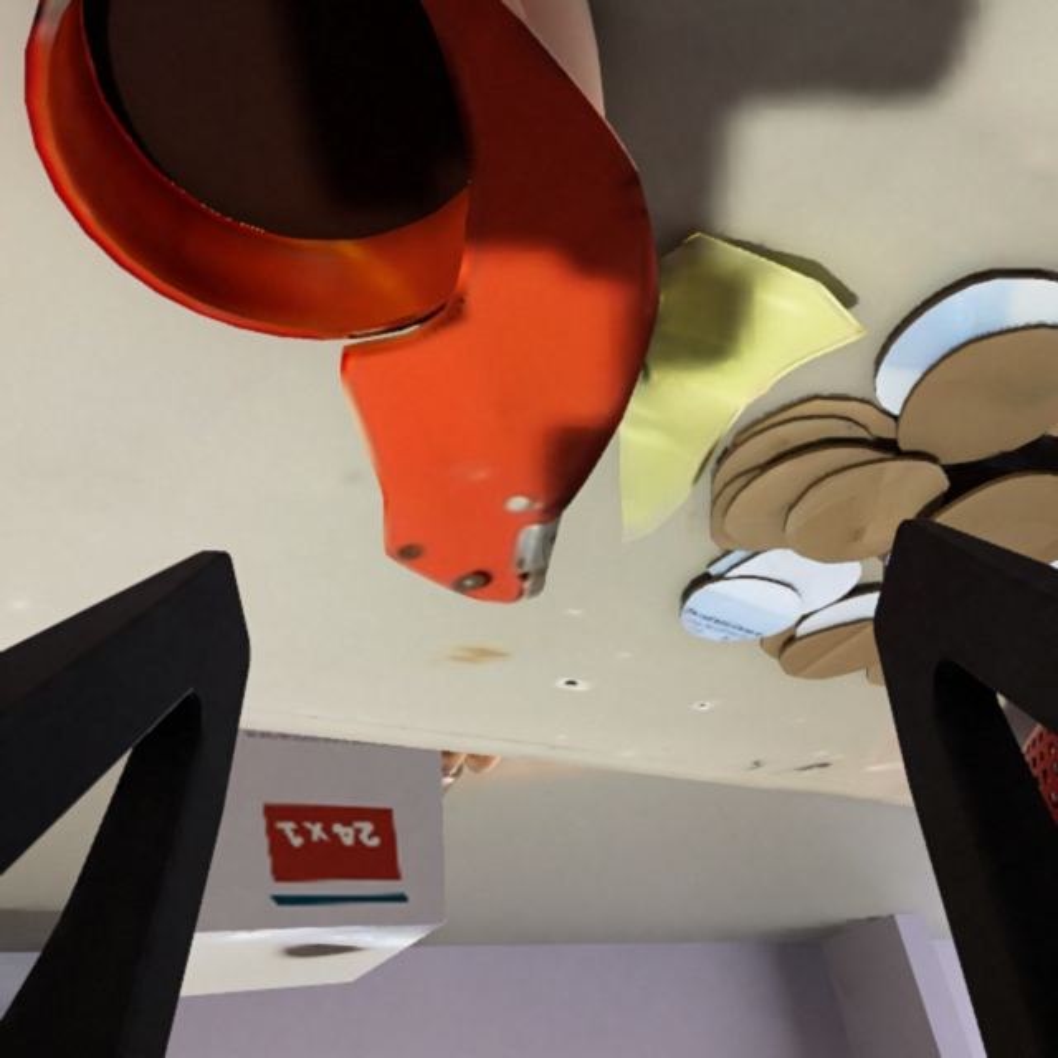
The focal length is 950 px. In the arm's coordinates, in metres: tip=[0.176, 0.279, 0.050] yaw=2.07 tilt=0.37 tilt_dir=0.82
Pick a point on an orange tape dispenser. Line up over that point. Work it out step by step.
Orange tape dispenser: at (409, 131)
Where the gripper would land: (491, 168)
Gap right in the image ≈ -0.011 m
Gap up in the image ≈ -0.012 m, ignoring height (the point only appears above the landing spot because of the viewpoint)
Image right, in the arm's axes = (cos(yaw), sin(yaw)) = (cos(2.07), sin(2.07)) = (-0.479, 0.878)
Image up, in the arm's axes = (-sin(yaw), cos(yaw)) = (-0.878, -0.479)
Move = gap right · image right + gap up · image up = -0.011 · (-0.479, 0.878) + (-0.012) · (-0.878, -0.479) = (0.016, -0.004) m
Goal = tip + move = (0.176, 0.279) + (0.016, -0.004) = (0.192, 0.275) m
Distance to move = √(0.016² + (-0.004)²) = 0.016 m
Lined up to begin with (within 0.02 m)? 0.016 < 0.02, so yes
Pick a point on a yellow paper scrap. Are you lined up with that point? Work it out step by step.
Yellow paper scrap: at (711, 295)
Where the gripper would land: (491, 168)
Gap right in the image ≈ 0.058 m
Gap up in the image ≈ -0.076 m
Image right, in the arm's axes = (cos(yaw), sin(yaw)) = (cos(2.07), sin(2.07)) = (-0.479, 0.878)
Image up, in the arm's axes = (-sin(yaw), cos(yaw)) = (-0.878, -0.479)
Move = gap right · image right + gap up · image up = 0.058 · (-0.479, 0.878) + (-0.076) · (-0.878, -0.479) = (0.039, 0.087) m
Goal = tip + move = (0.176, 0.279) + (0.039, 0.087) = (0.215, 0.366) m
Distance to move = √(0.039² + 0.087²) = 0.095 m
Lined up (within 0.02 m)? 0.095 ≥ 0.02, so no
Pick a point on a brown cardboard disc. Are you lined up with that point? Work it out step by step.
Brown cardboard disc: at (852, 657)
Where the gripper would land: (491, 168)
Gap right in the image ≈ 0.151 m
Gap up in the image ≈ -0.283 m
Image right, in the arm's axes = (cos(yaw), sin(yaw)) = (cos(2.07), sin(2.07)) = (-0.479, 0.878)
Image up, in the arm's axes = (-sin(yaw), cos(yaw)) = (-0.878, -0.479)
Move = gap right · image right + gap up · image up = 0.151 · (-0.479, 0.878) + (-0.283) · (-0.878, -0.479) = (0.176, 0.268) m
Goal = tip + move = (0.176, 0.279) + (0.176, 0.268) = (0.352, 0.547) m
Distance to move = √(0.176² + 0.268²) = 0.321 m
Lined up (within 0.02 m)? 0.321 ≥ 0.02, so no
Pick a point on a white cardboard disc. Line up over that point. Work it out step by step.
White cardboard disc: at (1012, 293)
Where the gripper would land: (491, 168)
Gap right in the image ≈ 0.138 m
Gap up in the image ≈ -0.082 m
Image right, in the arm's axes = (cos(yaw), sin(yaw)) = (cos(2.07), sin(2.07)) = (-0.479, 0.878)
Image up, in the arm's axes = (-sin(yaw), cos(yaw)) = (-0.878, -0.479)
Move = gap right · image right + gap up · image up = 0.138 · (-0.479, 0.878) + (-0.082) · (-0.878, -0.479) = (0.006, 0.160) m
Goal = tip + move = (0.176, 0.279) + (0.006, 0.160) = (0.182, 0.439) m
Distance to move = √(0.006² + 0.160²) = 0.160 m
Lined up to begin with (within 0.02 m)? 0.160 ≥ 0.02, so no
